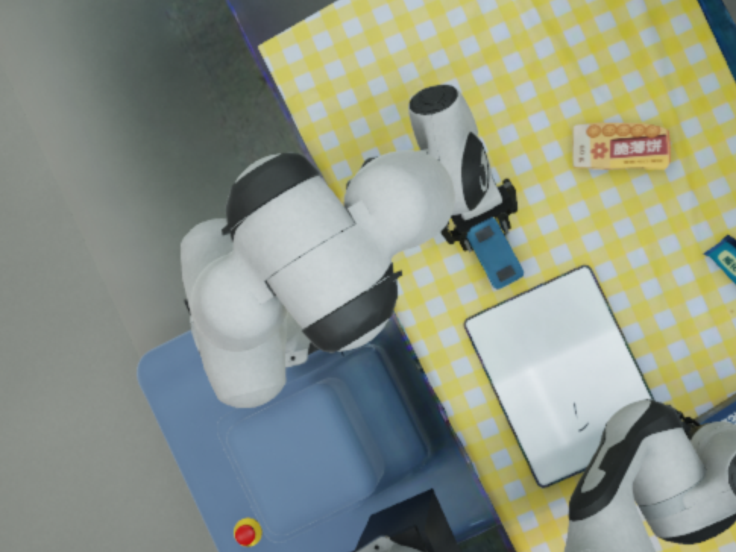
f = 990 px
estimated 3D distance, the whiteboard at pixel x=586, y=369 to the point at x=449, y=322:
0.2 meters
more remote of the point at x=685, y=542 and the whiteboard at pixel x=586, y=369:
The whiteboard at pixel x=586, y=369
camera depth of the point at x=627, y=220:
1.6 meters
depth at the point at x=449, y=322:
1.7 meters
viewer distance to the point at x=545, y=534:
1.6 meters
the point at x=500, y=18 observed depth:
1.7 meters
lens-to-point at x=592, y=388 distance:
1.6 meters
